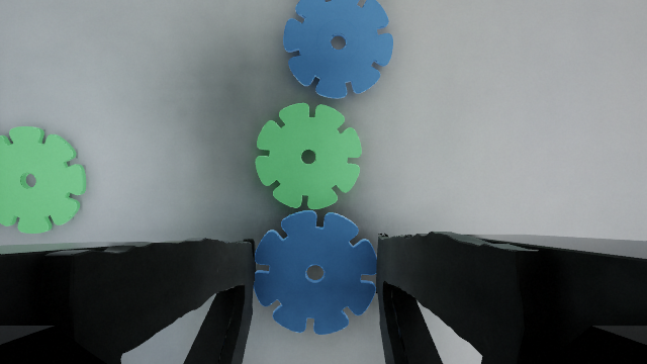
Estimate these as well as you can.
sensor-to-green snowflake block @ column 50, row 195 distance: 111 millimetres.
direct distance the green snowflake block @ column 50, row 195–the blue snowflake block @ column 308, row 301: 87 millimetres.
range to the blue snowflake block @ column 308, row 301: 94 millimetres.
